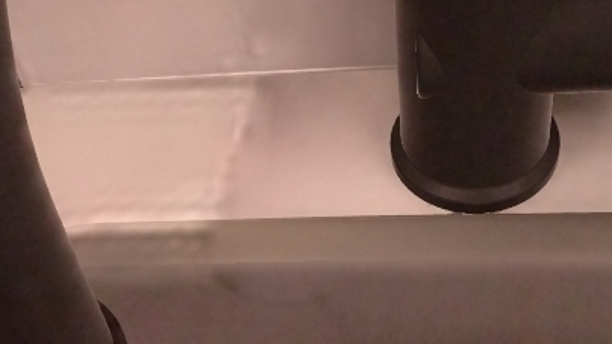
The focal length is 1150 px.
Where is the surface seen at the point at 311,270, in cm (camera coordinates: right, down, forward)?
(0.1, 2.0, 24.0)

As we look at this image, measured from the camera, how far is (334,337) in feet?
0.836

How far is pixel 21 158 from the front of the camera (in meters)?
0.098

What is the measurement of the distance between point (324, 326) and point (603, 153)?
72 millimetres

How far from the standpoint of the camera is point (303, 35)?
0.890ft

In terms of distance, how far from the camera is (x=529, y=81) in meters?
0.222

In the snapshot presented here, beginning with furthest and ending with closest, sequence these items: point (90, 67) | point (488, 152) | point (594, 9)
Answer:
point (90, 67)
point (488, 152)
point (594, 9)

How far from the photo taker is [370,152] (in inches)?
10.33

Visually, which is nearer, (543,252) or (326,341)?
(543,252)

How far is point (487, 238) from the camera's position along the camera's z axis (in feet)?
0.778

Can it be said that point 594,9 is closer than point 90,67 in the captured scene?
Yes

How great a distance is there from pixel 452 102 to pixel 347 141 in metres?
0.044

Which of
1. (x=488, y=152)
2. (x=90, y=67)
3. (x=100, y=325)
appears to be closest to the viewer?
(x=100, y=325)

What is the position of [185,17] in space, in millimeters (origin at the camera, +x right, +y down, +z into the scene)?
(-28, -36, 268)

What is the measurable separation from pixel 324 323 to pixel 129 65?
0.081m

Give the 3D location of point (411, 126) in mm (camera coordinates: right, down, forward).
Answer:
(22, -9, 242)

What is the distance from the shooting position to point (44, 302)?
107mm

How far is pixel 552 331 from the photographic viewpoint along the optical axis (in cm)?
24.8

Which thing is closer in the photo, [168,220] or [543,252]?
[543,252]

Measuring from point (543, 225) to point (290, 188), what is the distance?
0.184 feet

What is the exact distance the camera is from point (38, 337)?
10.8cm

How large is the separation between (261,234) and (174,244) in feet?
0.061

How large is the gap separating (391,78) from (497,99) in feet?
0.182
